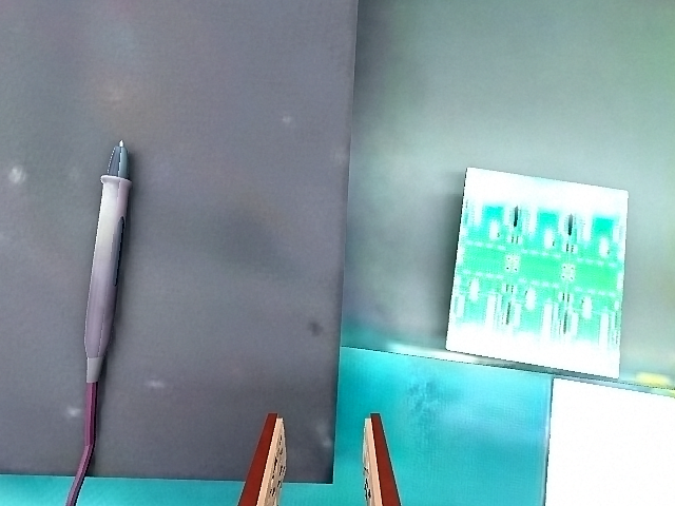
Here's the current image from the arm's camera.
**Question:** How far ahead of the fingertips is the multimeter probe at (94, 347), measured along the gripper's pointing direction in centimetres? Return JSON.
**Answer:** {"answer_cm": 4.2}

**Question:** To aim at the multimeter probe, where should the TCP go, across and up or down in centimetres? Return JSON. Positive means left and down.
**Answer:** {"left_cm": 12.3, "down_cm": -0.9}

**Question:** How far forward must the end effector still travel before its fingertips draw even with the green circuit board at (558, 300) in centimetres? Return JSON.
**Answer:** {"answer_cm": 11.1}

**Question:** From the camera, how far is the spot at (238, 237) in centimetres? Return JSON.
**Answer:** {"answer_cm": 15.6}

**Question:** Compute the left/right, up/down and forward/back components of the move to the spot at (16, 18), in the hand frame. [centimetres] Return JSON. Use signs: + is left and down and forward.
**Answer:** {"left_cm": 20.1, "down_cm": -18.7, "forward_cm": 13.9}

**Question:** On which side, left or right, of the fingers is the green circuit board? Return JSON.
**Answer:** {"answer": "right"}

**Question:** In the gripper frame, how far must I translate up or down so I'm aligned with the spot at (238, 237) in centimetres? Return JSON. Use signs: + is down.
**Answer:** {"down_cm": -5.9}

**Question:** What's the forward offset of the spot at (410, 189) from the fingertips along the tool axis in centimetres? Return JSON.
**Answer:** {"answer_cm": 18.3}

